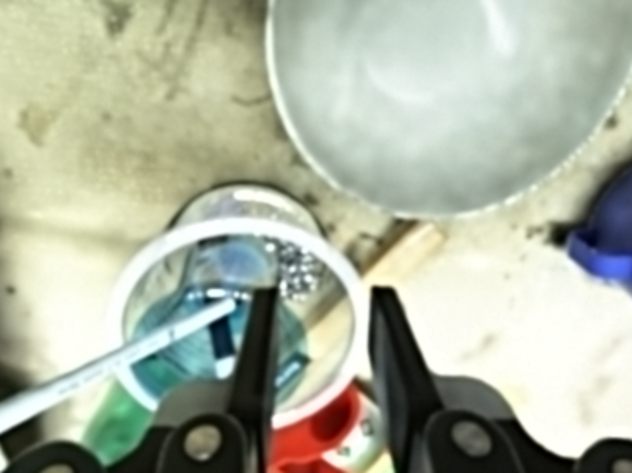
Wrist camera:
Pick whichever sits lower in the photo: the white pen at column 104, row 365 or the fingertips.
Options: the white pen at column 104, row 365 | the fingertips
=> the white pen at column 104, row 365
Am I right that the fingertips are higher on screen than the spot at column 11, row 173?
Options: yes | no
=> no
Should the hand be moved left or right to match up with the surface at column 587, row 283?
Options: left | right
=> right
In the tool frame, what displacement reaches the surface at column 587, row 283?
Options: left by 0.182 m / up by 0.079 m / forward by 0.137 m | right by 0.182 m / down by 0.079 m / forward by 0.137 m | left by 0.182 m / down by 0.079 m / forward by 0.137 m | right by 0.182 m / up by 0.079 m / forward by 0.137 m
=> right by 0.182 m / down by 0.079 m / forward by 0.137 m
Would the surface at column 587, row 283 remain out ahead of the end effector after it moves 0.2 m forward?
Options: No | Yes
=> No
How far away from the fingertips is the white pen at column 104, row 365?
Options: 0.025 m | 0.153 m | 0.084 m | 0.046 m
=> 0.084 m
